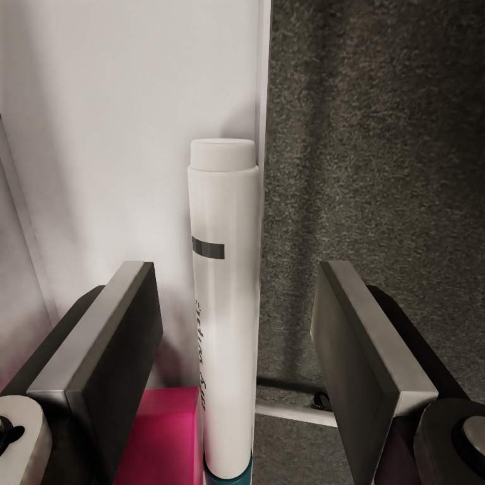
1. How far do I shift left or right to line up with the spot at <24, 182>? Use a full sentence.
Measured left/right from the fingertips, the spot at <24, 182> sits 5.9 cm to the left.
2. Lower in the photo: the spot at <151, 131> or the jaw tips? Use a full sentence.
The jaw tips are lower in the photo.
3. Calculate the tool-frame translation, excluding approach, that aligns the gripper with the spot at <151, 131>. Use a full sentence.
To line the gripper up with the spot at <151, 131> in its own frame, it should move 2.0 cm to the left and 4.1 cm up.
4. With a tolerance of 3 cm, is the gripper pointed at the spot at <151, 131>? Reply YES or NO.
NO
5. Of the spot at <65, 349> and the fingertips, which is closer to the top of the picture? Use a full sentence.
The fingertips are closer to the top edge than the spot at <65, 349>.
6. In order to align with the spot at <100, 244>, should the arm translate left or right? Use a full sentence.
To center on the spot at <100, 244>, the arm must translate left.
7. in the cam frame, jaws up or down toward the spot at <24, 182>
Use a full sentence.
To aim directly at the spot at <24, 182>, the end effector must shift, in its own camera frame, up.
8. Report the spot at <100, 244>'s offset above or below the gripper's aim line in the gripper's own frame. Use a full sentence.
In the wrist camera image, the vertical offset of the spot at <100, 244> from the gripper's pointing line is 1.0 cm up.
